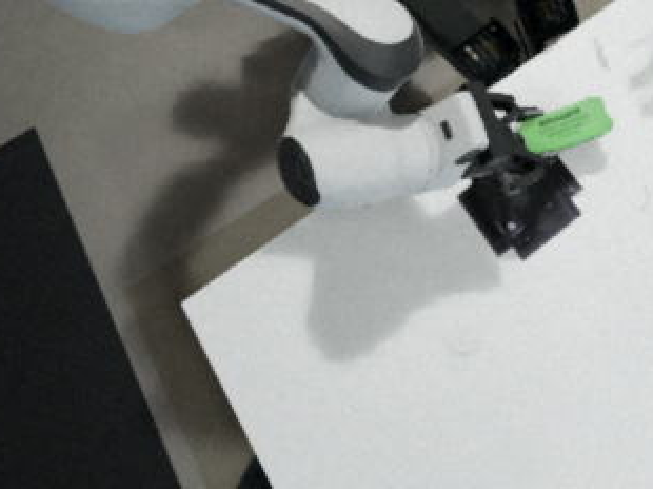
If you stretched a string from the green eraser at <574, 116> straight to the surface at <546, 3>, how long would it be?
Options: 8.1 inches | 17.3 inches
17.3 inches
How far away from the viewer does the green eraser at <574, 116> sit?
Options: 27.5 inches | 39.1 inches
27.5 inches
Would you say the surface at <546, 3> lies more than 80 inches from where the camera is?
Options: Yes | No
No
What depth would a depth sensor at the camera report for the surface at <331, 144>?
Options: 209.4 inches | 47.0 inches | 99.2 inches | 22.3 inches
22.3 inches
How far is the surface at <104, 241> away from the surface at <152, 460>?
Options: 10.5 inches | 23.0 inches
23.0 inches
